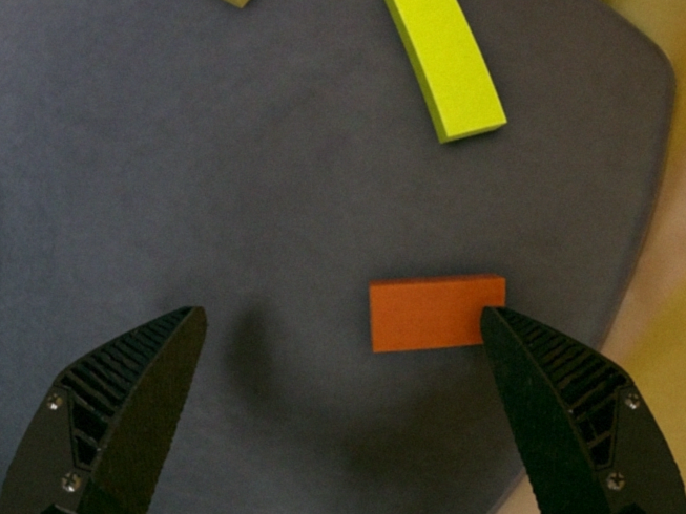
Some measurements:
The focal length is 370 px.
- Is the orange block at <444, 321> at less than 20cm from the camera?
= Yes.
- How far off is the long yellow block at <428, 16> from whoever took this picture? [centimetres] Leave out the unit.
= 13.2
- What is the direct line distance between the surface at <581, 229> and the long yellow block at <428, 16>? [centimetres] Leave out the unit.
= 12.4
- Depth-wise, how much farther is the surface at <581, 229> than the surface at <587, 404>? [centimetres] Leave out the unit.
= 8.4
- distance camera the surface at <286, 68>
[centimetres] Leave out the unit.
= 15.0
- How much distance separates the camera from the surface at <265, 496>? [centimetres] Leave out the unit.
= 17.4
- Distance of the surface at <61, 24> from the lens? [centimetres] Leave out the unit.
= 14.6
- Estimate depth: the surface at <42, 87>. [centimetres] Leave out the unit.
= 15.0
